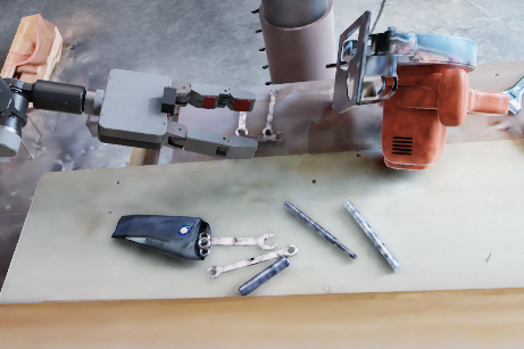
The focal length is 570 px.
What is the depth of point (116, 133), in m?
0.953
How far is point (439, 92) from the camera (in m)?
0.821
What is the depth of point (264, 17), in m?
1.233
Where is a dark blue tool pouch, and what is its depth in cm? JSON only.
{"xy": [196, 235], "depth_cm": 95.3}
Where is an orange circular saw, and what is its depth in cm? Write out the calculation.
Position in the image: (433, 85)
Opposite edges: (353, 21), (453, 127)
Size in the image = √((453 − 353)² + (127 − 21)²) = 146 px
Real size ≈ 21.9 cm
Depth = focal length × real size ÷ size in the image = 570 × 21.9 ÷ 146 = 85.5 cm
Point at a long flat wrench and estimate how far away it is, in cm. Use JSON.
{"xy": [238, 242], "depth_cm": 95.4}
